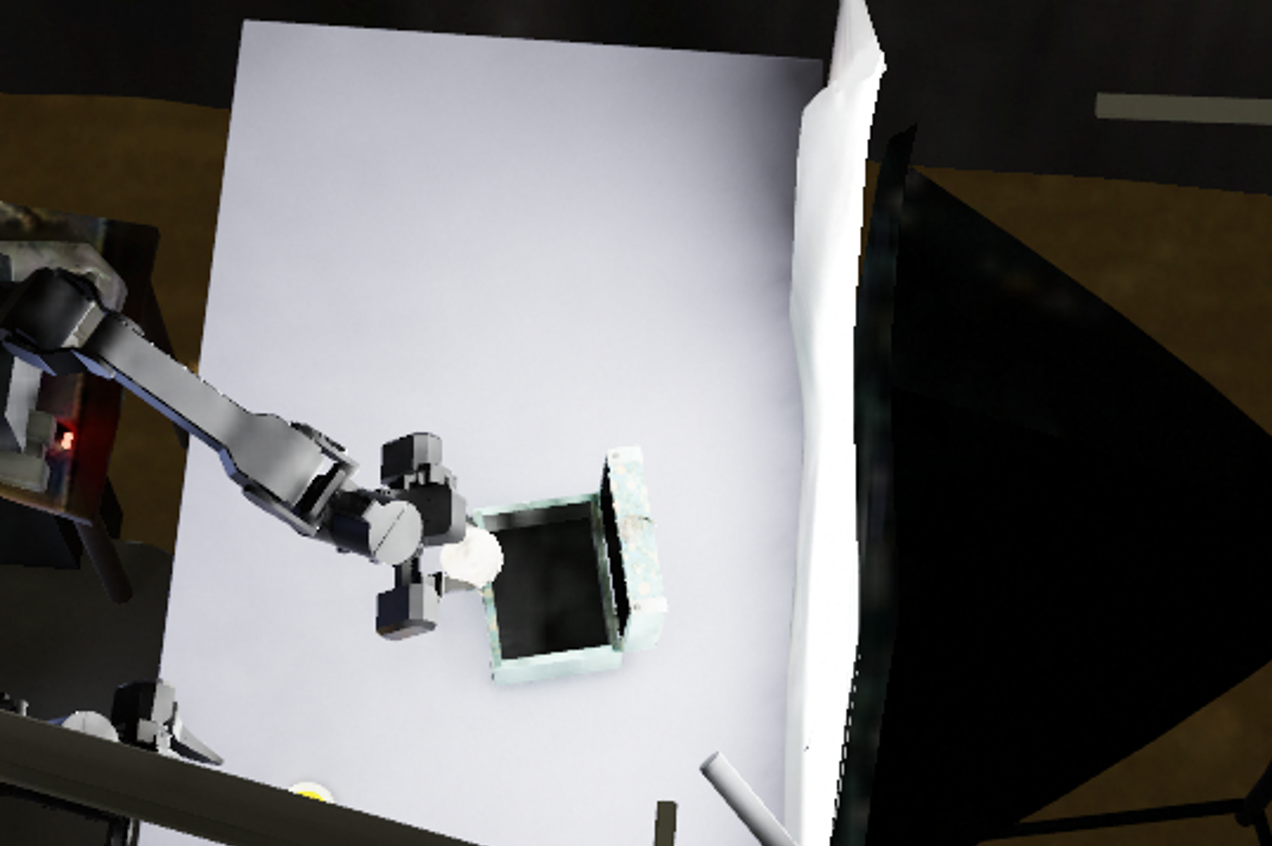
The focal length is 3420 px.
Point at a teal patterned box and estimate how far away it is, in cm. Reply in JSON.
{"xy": [537, 622], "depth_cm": 327.4}
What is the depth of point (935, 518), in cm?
318.2
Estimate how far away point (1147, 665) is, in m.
3.02
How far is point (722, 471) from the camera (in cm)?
334.9
